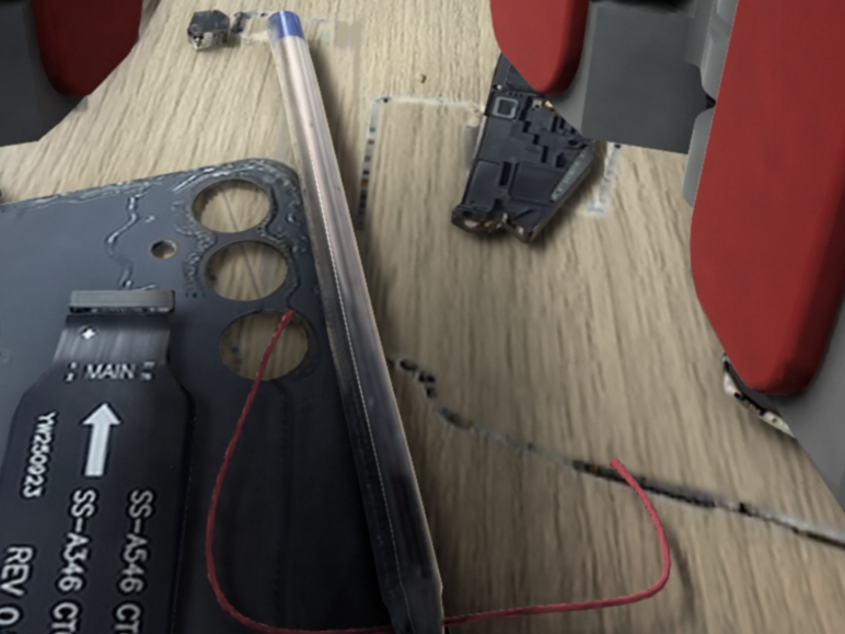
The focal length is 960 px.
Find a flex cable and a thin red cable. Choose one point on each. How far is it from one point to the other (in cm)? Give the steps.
Flex cable: at (99, 537), depth ≈ 11.9 cm
Thin red cable: at (373, 630), depth ≈ 11.1 cm
Difference across the image ≈ 3.5 cm
Depth difference = 11.9 - 11.1 = 0.8 cm
Straight-line distance = √(difference across the image² + depth difference²) = √(3.5² + 0.8²) = 3.6 cm
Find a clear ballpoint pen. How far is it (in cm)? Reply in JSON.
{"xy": [421, 609], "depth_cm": 10.6}
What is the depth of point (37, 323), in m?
0.146
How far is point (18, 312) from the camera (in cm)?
14.8
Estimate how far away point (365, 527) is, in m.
0.123
